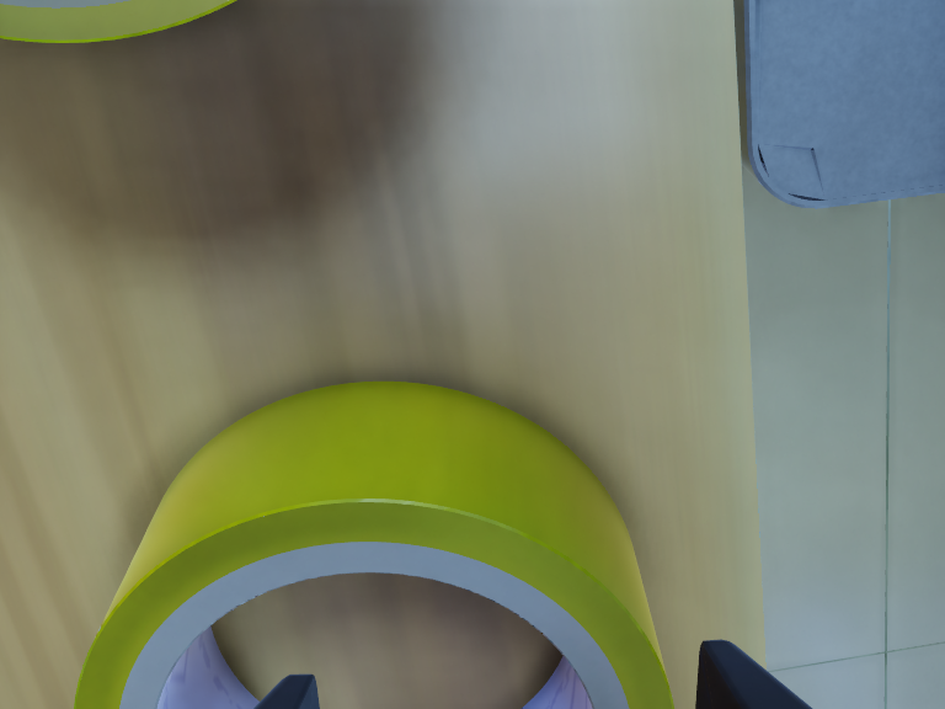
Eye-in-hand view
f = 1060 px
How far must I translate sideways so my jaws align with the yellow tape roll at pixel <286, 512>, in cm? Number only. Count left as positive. 3.2
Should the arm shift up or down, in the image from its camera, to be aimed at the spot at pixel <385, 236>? up
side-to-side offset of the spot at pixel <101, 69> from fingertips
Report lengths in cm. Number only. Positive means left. 6.5
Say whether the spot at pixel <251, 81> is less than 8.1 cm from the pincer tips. No.
